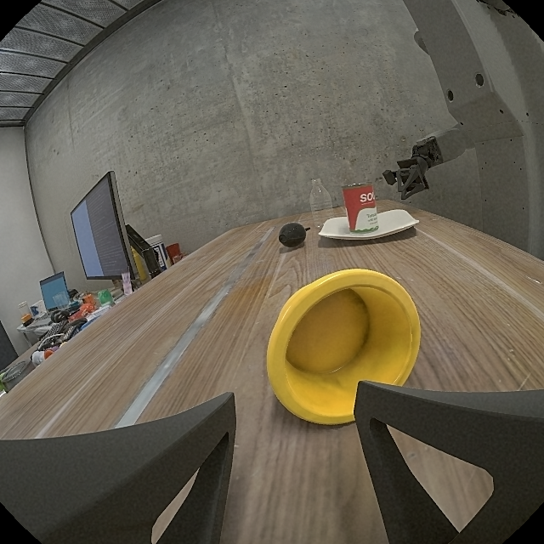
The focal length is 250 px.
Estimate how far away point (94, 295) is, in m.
1.317
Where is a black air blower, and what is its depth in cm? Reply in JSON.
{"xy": [290, 231], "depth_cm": 48.1}
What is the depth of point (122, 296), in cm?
105.1
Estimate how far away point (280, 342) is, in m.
0.106
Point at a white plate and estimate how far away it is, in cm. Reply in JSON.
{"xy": [399, 219], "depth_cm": 50.6}
